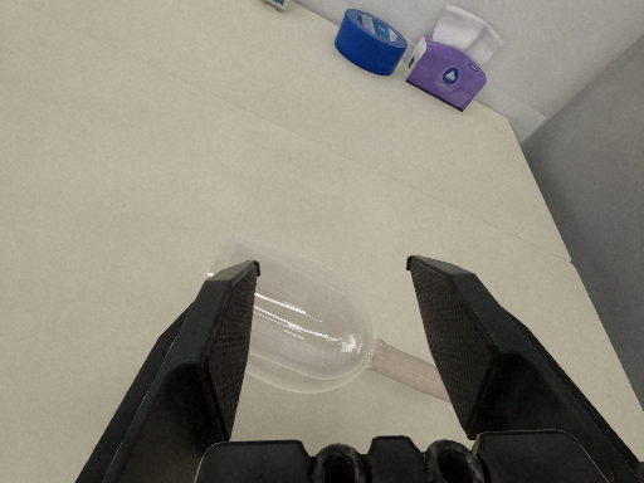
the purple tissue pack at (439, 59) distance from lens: 20.4 inches.
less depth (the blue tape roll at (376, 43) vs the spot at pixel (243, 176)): The spot at pixel (243, 176).
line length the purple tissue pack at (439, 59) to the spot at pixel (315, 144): 13.7 inches.
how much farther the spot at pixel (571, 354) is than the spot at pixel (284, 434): 4.9 inches.
